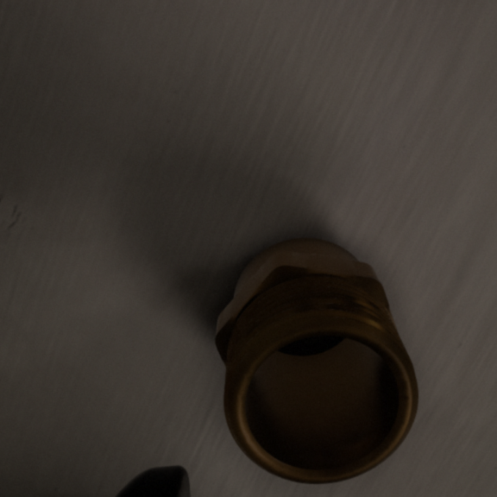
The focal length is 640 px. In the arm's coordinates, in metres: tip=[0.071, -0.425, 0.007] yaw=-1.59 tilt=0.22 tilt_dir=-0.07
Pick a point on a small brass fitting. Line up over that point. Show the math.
Small brass fitting: at (354, 386)
Going straight down, the gripper lands at: (306, 304)
Gap right in the image ~ 0.006 m
Gap up in the image ~ -0.008 m
Image right, in the arm's axes = (cos(yaw), sin(yaw)) = (cos(-1.59), sin(-1.59)) = (-0.019, -1.000)
Image up, in the arm's axes = (-sin(yaw), cos(yaw)) = (1.000, -0.019)
Move = gap right * image right + gap up * image up = 0.006 * (-0.019, -1.000) + (-0.008) * (1.000, -0.019) = (-0.008, -0.006) m
Goal = tip + move = (0.071, -0.425) + (-0.008, -0.006) = (0.063, -0.431) m
Length of the move = sqrt((-0.008)**2 + (-0.006)**2) = 0.010 m
Lined up to begin with (within 0.02 m)? 0.010 < 0.02, so yes
